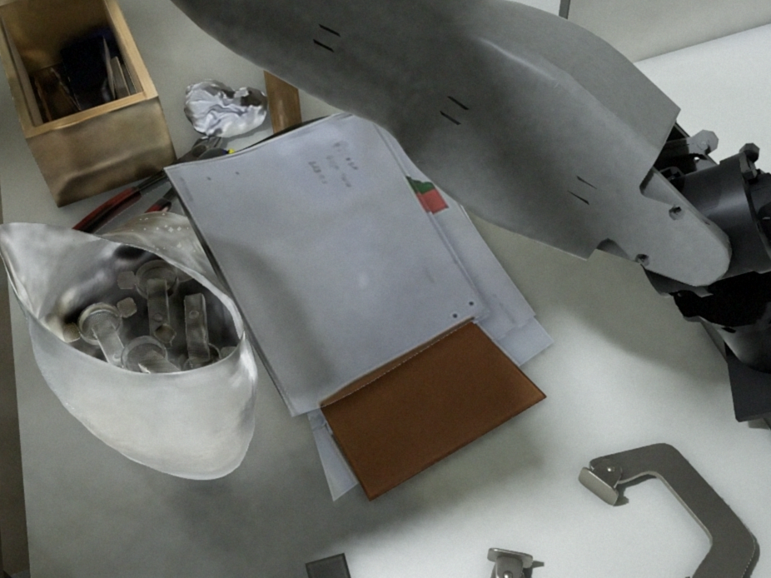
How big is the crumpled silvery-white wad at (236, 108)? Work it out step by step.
True span ~ 7.5 cm
Edge pixels: (184, 108), (268, 108)
Span in the image = 268 - 184 = 84 px
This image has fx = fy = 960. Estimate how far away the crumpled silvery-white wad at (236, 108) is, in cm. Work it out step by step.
Distance from the camera = focal length * true span / span in the image = 960 * 7.5 / 84 = 85.7 cm
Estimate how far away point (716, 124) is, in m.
0.818
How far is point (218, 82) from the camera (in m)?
0.878
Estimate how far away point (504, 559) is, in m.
0.615
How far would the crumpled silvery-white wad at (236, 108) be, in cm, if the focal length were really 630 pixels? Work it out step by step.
Distance from the camera = focal length * true span / span in the image = 630 * 7.5 / 84 = 56.2 cm
